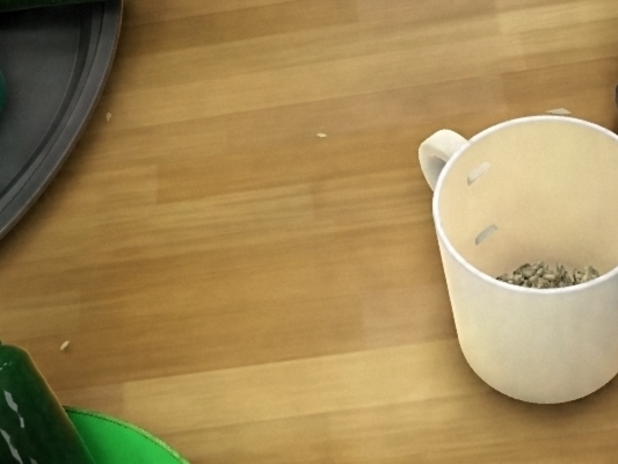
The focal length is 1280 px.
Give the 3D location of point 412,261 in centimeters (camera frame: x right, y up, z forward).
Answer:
(4.1, -1.2, 50.3)

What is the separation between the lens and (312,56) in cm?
57.7

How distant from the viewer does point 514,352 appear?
1.396 feet

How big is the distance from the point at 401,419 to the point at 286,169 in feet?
0.42

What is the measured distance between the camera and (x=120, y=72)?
1.936ft

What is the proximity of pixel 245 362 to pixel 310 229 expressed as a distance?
65 millimetres

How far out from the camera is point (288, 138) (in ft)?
1.81

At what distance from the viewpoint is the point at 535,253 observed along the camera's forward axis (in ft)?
1.59

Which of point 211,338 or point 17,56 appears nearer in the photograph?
point 211,338

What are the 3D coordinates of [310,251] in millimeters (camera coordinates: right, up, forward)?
(0, -8, 514)

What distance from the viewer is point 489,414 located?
0.46 metres

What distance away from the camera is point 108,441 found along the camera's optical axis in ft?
1.34

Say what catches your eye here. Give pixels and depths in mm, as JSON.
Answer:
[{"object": "white mug", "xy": [596, 174], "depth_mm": 439}]

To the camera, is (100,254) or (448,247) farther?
(100,254)

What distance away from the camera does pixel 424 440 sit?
458mm

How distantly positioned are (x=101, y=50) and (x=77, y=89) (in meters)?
0.02

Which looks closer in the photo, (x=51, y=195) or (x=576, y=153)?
(x=576, y=153)

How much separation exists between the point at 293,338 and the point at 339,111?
0.11 metres
